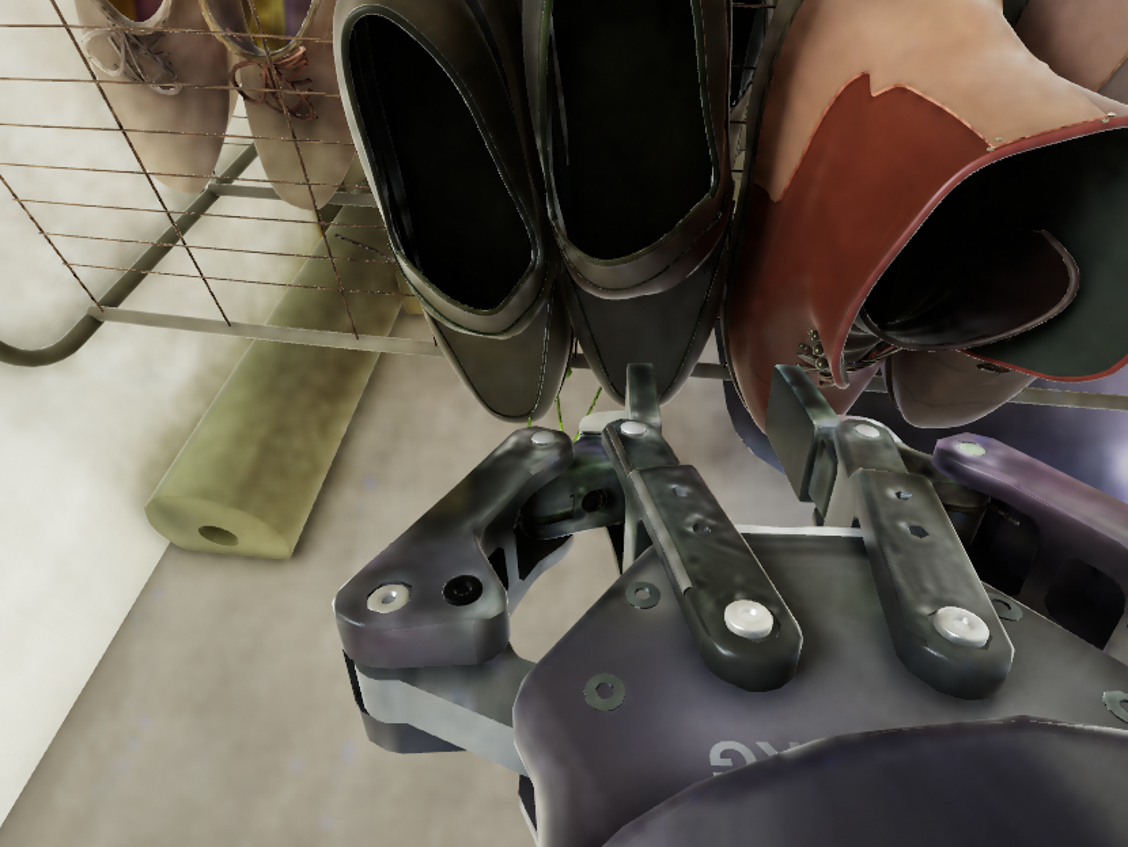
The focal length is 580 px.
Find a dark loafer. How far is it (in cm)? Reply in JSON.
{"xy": [591, 29], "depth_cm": 26.2}
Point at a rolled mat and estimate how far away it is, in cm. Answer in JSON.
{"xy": [252, 450], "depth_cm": 58.3}
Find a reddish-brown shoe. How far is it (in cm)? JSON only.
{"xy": [873, 44], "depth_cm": 19.8}
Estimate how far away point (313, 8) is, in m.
0.390
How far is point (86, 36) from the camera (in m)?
0.406
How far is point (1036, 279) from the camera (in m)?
0.201
